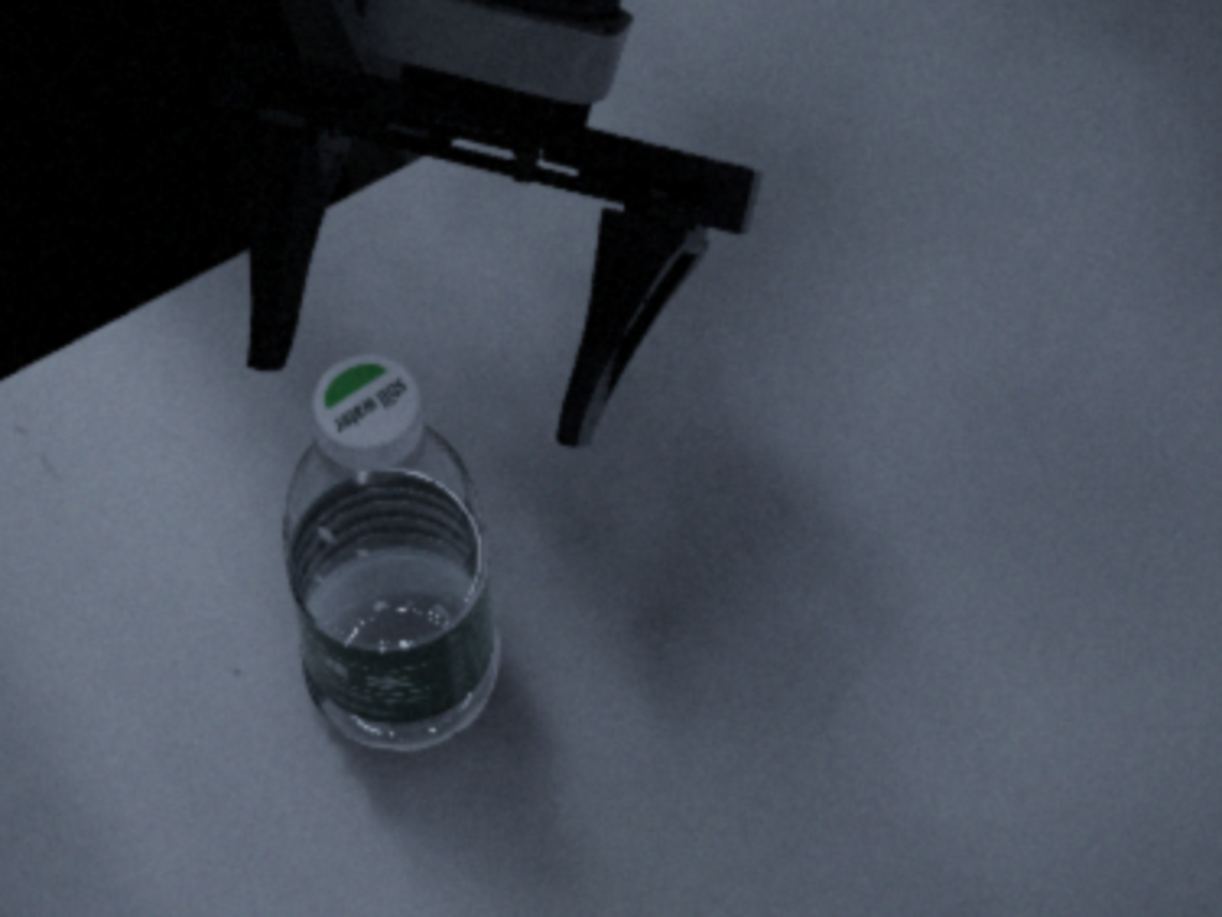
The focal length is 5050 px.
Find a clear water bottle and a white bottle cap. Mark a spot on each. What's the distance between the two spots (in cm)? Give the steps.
Clear water bottle: pixel (388, 577), depth ≈ 145.7 cm
White bottle cap: pixel (355, 421), depth ≈ 141.5 cm
Difference across the image ≈ 4.7 cm
Depth difference = 145.7 - 141.5 = 4.2 cm
Total distance = sqrt(difference across the image^2 + depth difference^2) = sqrt(4.7^2 + 4.2^2) = 6.3 cm
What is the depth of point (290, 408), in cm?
162.4
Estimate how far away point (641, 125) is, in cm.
166.8
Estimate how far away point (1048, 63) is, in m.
1.67
